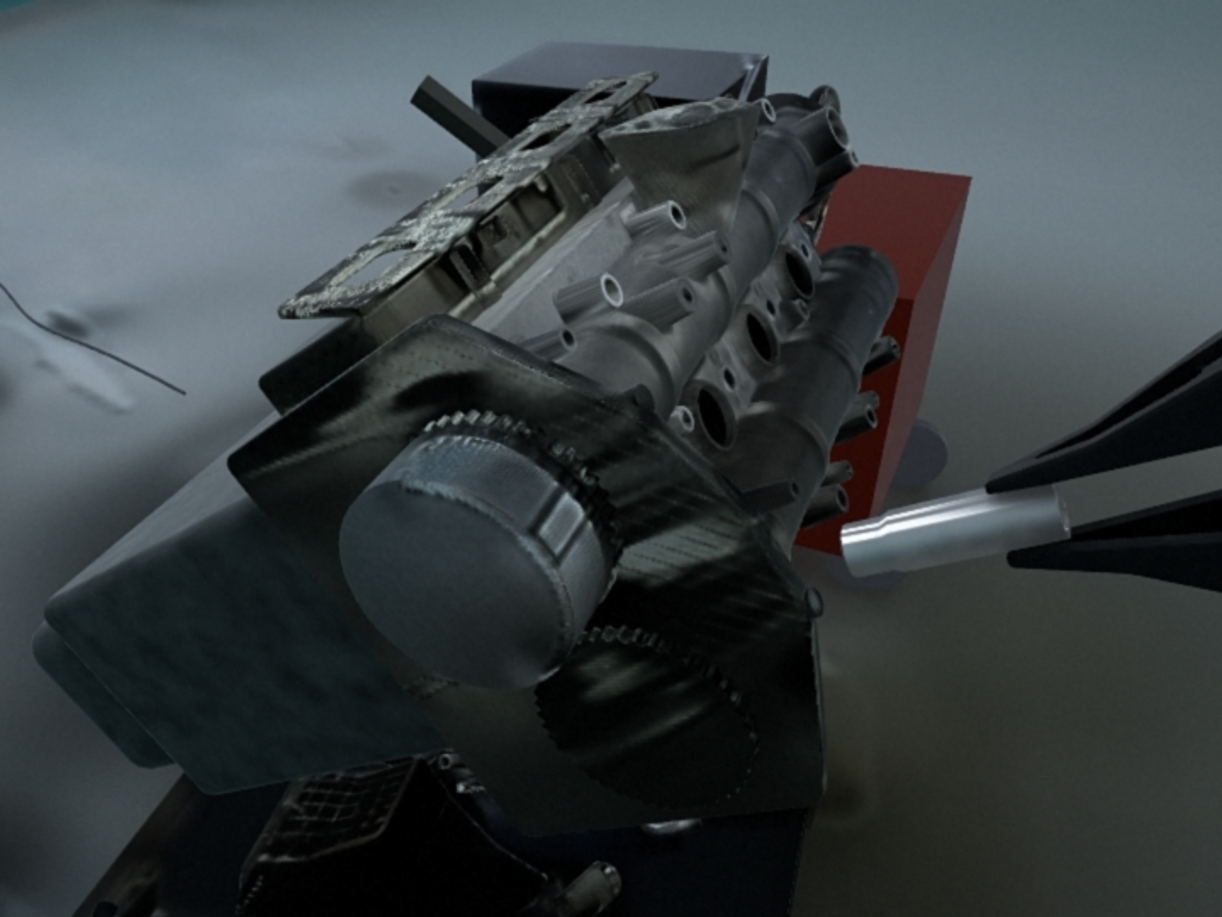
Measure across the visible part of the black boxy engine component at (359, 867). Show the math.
Actual span ≈ 29.5 cm
Endpoints: (247, 857), (544, 886)
Apparent span = √((544 − 247)² + (886 − 857)²) = 298 px
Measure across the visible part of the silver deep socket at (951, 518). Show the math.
Actual span ≈ 2.0 cm
Endpoints: (947, 495), (959, 560)
Apparent span = √((959 − 947)² + (560 − 495)²) = 66 px
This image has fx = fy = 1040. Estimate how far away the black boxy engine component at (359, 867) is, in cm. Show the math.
Depth = focal length × actual span / apparent span = 1040 × 29.5 / 298 = 103.0 cm
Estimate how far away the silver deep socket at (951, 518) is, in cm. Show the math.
Depth = focal length × actual span / apparent span = 1040 × 2.0 / 66 = 31.5 cm
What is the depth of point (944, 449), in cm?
171.5
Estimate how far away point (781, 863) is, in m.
1.08
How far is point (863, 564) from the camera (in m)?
0.33
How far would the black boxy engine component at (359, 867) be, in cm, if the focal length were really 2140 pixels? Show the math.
Depth = focal length × actual span / apparent span = 2140 × 29.5 / 298 = 211.8 cm
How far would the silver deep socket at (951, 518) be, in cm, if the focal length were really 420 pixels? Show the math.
Depth = focal length × actual span / apparent span = 420 × 2.0 / 66 = 12.7 cm
